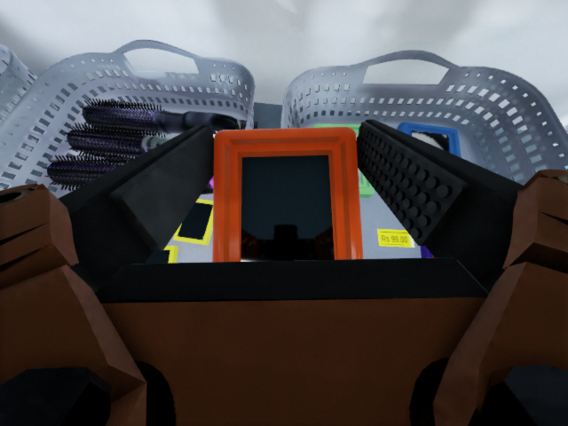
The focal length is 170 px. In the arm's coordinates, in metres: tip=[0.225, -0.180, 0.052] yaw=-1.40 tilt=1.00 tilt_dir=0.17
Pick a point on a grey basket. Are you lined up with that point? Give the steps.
Grey basket: at (358, 75)
Where the gripper would land if lowered vertically: (286, 193)
Gap right in the picture ≈ 0.086 m
Gap up in the picture ≈ 0.134 m
Picture right, in the arm's axes = (cos(yaw), sin(yaw)) = (cos(-1.40), sin(-1.40)) = (0.170, -0.985)
Picture up, in the arm's axes = (-sin(yaw), cos(yaw)) = (0.985, 0.170)
Move = gap right * picture right + gap up * picture up = 0.086 * (0.170, -0.985) + 0.134 * (0.985, 0.170) = (0.147, -0.062) m
Target = tip + move = (0.225, -0.180) + (0.147, -0.062) = (0.372, -0.242) m
Distance to move = sqrt(0.147^2 + (-0.062)^2) = 0.160 m
Lined up (within 0.02 m)? 0.160 >= 0.02, so no
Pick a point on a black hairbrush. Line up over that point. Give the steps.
Black hairbrush: at (82, 170)
Where the gripper would land if lowered vertically: (286, 193)
Gap right in the picture ≈ -0.234 m
Gap up in the picture ≈ 0.036 m
Picture right, in the arm's axes = (cos(yaw), sin(yaw)) = (cos(-1.40), sin(-1.40)) = (0.170, -0.985)
Picture up, in the arm's axes = (-sin(yaw), cos(yaw)) = (0.985, 0.170)
Move = gap right * picture right + gap up * picture up = -0.234 * (0.170, -0.985) + 0.036 * (0.985, 0.170) = (-0.004, 0.237) m
Target = tip + move = (0.225, -0.180) + (-0.004, 0.237) = (0.221, 0.057) m
Distance to move = sqrt((-0.004)^2 + 0.237^2) = 0.237 m
Lined up to begin with (within 0.02 m)? 0.237 >= 0.02, so no
